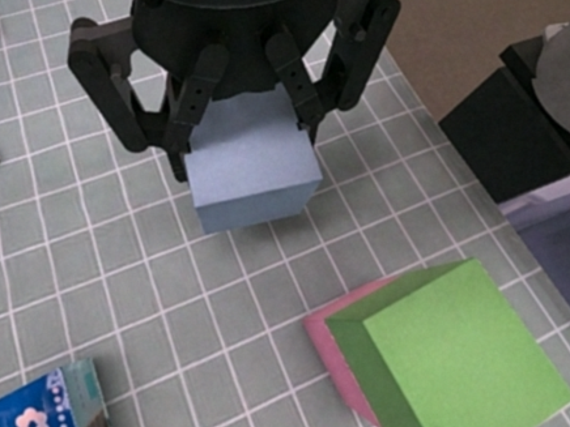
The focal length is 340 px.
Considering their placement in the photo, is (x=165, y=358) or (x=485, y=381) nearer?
(x=485, y=381)

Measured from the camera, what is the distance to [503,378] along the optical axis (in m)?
0.176

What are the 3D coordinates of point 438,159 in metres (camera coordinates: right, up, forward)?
(0.155, 0.058, 0.374)

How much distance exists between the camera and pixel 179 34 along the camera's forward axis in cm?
12.0

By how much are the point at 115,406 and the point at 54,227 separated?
161 mm

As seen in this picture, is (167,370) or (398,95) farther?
(398,95)

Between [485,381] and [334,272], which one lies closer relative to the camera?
[485,381]

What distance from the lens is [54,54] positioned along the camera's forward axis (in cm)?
33.6

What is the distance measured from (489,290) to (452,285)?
0.018 m

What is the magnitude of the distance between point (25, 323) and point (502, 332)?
33.0cm

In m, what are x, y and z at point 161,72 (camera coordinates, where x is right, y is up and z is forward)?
(-0.139, 0.158, 0.351)

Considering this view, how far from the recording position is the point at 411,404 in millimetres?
166

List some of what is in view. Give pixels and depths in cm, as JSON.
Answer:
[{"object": "pink cube", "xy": [352, 388], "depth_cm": 24.7}, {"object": "green cube", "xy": [488, 375], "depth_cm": 17.5}]

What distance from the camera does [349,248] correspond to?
1.082ft

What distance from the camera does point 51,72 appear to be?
0.329 meters

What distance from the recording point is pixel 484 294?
0.610ft

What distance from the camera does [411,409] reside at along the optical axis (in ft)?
0.547

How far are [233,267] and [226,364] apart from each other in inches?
3.11
